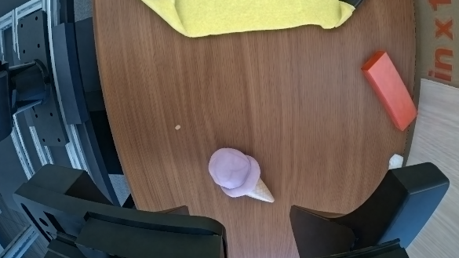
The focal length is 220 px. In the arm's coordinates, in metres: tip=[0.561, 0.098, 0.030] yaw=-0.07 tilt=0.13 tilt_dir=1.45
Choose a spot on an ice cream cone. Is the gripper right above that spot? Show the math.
Ice cream cone: pixel (244, 169)
Where the gripper would land: (239, 183)
Offset right in the picture ≈ 0.005 m
Offset up in the picture ≈ 0.012 m
Picture right, in the arm's axes = (cos(yaw), sin(yaw)) = (cos(-0.07), sin(-0.07)) = (0.998, -0.070)
Picture up, in the arm's axes = (-sin(yaw), cos(yaw)) = (0.070, 0.998)
Move = offset right · picture right + offset up · picture up = 0.005 · (0.998, -0.070) + 0.012 · (0.070, 0.998) = (0.006, 0.012) m
New position = tip + move = (0.561, 0.098) + (0.006, 0.012) = (0.567, 0.110) m
Length of the move = √(0.006² + 0.012²) = 0.013 m
Lined up (within 0.02 m)? 0.013 < 0.02, so yes
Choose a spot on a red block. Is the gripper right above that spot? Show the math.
Red block: pixel (398, 108)
Where the gripper would land: (239, 183)
Offset right in the picture ≈ 0.166 m
Offset up in the picture ≈ 0.056 m
Picture right, in the arm's axes = (cos(yaw), sin(yaw)) = (cos(-0.07), sin(-0.07)) = (0.998, -0.070)
Picture up, in the arm's axes = (-sin(yaw), cos(yaw)) = (0.070, 0.998)
Move = offset right · picture right + offset up · picture up = 0.166 · (0.998, -0.070) + 0.056 · (0.070, 0.998) = (0.170, 0.044) m
New position = tip + move = (0.561, 0.098) + (0.170, 0.044) = (0.731, 0.142) m
Length of the move = √(0.170² + 0.044²) = 0.176 m
Lined up (within 0.02 m)? 0.176 ≥ 0.02, so no
